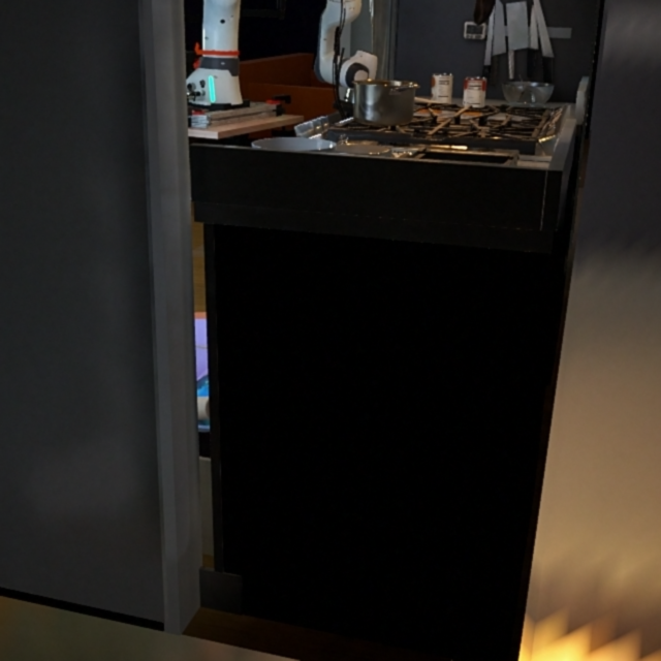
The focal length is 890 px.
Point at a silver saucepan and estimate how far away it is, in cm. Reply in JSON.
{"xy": [387, 102], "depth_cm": 229.1}
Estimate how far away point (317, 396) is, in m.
1.698
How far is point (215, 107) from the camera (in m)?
2.759
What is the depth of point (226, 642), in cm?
184.2
